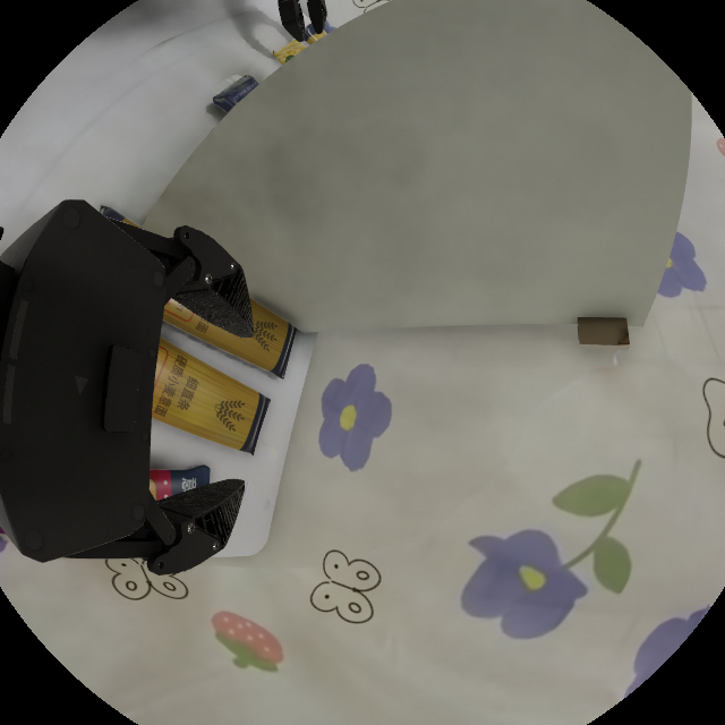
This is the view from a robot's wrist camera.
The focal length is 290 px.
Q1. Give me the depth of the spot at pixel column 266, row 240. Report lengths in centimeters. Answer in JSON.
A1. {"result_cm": 21.1}

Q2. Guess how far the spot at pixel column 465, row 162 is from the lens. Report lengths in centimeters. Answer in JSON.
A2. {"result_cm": 11.2}

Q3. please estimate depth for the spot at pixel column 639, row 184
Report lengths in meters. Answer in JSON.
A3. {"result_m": 0.077}

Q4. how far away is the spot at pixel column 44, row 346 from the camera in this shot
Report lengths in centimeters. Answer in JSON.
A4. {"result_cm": 3.4}

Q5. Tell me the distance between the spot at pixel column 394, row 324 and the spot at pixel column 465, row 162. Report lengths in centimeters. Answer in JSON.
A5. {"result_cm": 20.9}

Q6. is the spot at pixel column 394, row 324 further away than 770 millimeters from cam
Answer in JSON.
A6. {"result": false}

